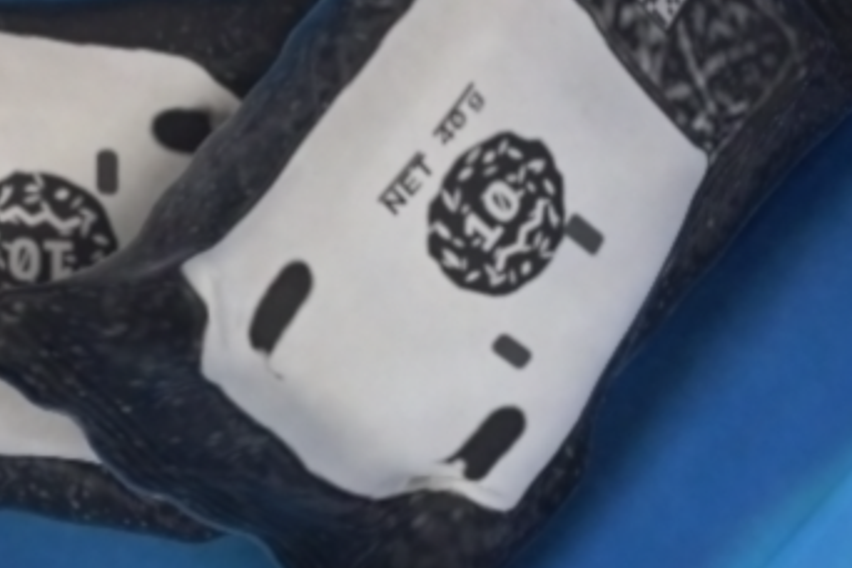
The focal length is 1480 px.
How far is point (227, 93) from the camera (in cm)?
20.1
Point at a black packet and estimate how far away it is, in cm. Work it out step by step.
Position in the image: (472, 173)
Opposite edges: (279, 54), (632, 357)
Apparent size = sqrt((632 - 279)^2 + (357 - 54)^2) = 465 px
Physical size: about 6.4 cm
Depth = focal length * physical size / apparent size = 1480 * 6.4 / 465 = 20.4 cm
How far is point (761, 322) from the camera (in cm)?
21.3
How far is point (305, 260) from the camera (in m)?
0.178
